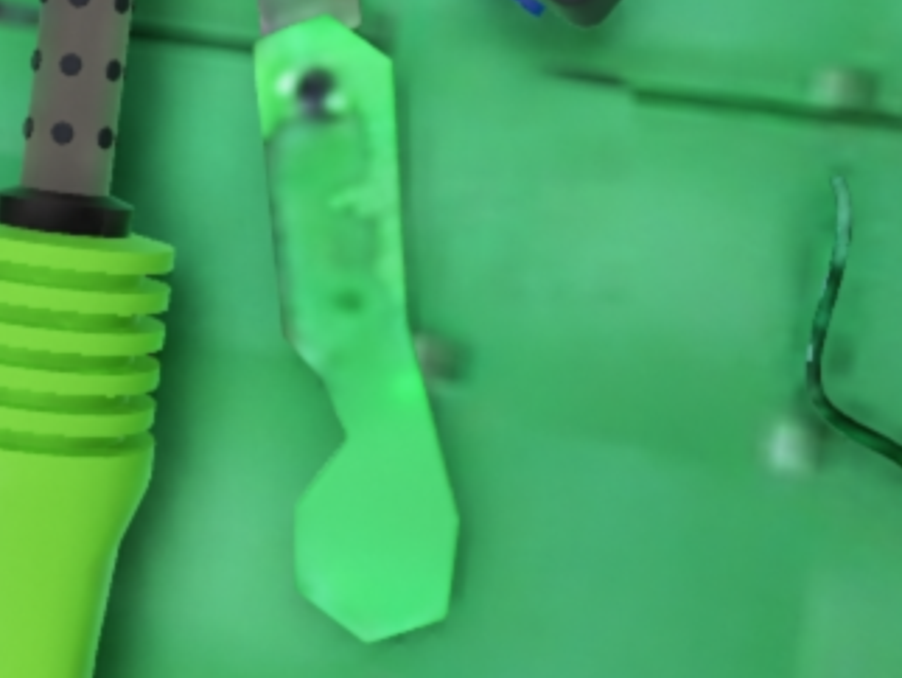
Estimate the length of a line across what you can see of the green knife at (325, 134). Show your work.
True span ≈ 1.5 cm
Edge pixels: (263, 140), (397, 129)
Span in pixels = √((397 − 263)² + (140 − 129)²) = 134 px
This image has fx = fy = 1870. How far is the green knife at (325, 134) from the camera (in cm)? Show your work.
Distance = focal length × true span ÷ span in pixels = 1870 × 1.5 ÷ 134 = 20.9 cm
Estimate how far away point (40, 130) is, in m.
0.201
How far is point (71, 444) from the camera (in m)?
0.199
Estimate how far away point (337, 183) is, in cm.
21.4
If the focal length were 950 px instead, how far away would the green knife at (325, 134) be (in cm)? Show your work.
Distance = focal length × true span ÷ span in pixels = 950 × 1.5 ÷ 134 = 10.6 cm
